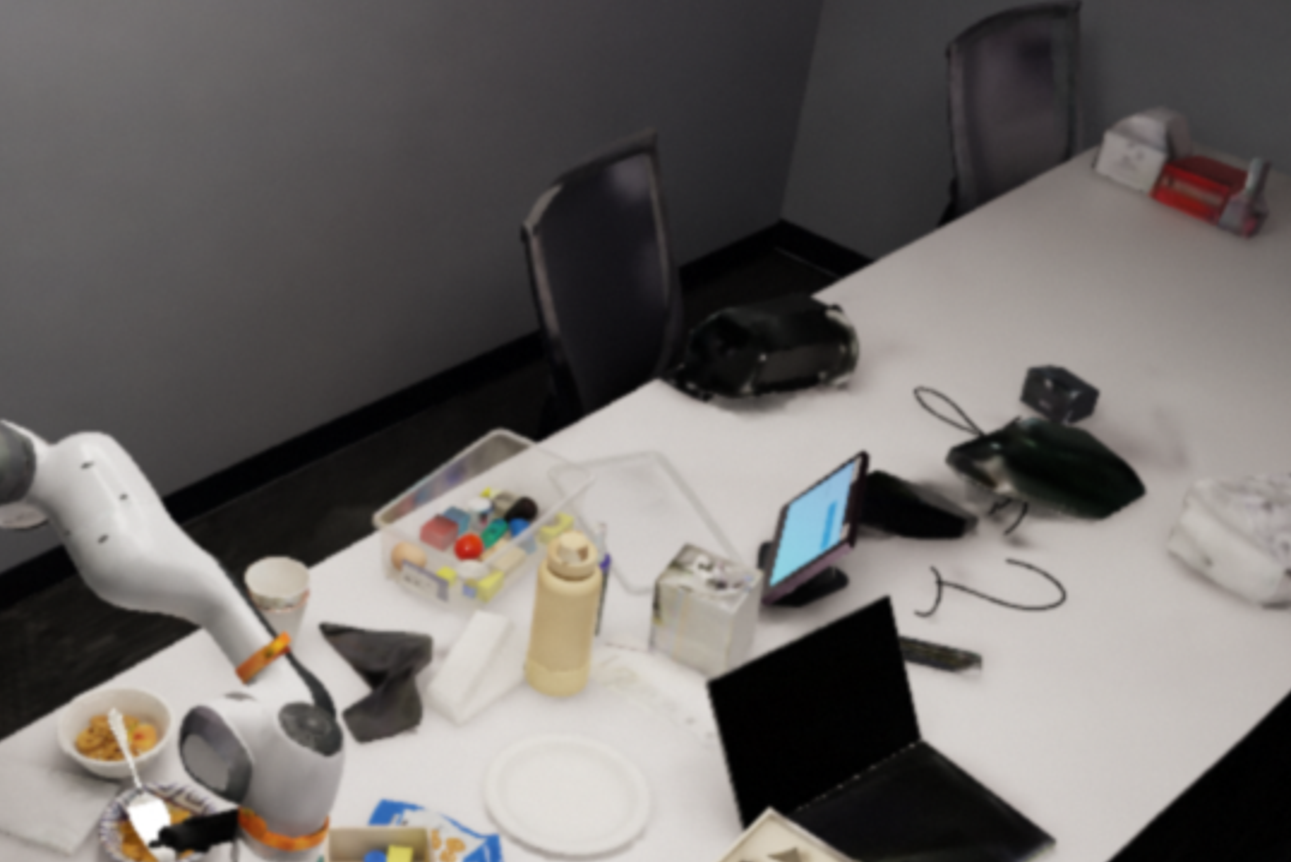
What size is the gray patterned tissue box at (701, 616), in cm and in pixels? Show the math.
True span ≈ 16.9 cm
Opposite edges: (683, 665), (724, 557)
Apparent span = √((724 - 683)² + (665 - 557)²) = 116 px
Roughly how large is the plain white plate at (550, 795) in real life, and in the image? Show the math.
True span ≈ 22.2 cm
Opposite edges: (485, 777), (649, 810)
Apparent span = √((649 - 485)² + (810 - 777)²) = 167 px
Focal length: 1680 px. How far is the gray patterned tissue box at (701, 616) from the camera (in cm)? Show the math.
Distance from the camera = focal length · true span / apparent span = 1680 · 16.9 / 116 = 244.8 cm
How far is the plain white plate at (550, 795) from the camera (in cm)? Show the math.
Distance from the camera = focal length · true span / apparent span = 1680 · 22.2 / 167 = 223.3 cm
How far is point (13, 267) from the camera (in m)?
3.208
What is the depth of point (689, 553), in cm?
246.8
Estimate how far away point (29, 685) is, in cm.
344.8
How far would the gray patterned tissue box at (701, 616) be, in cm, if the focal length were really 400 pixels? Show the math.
Distance from the camera = focal length · true span / apparent span = 400 · 16.9 / 116 = 58.3 cm
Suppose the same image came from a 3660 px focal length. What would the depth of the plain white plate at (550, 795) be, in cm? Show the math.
Distance from the camera = focal length · true span / apparent span = 3660 · 22.2 / 167 = 486.5 cm
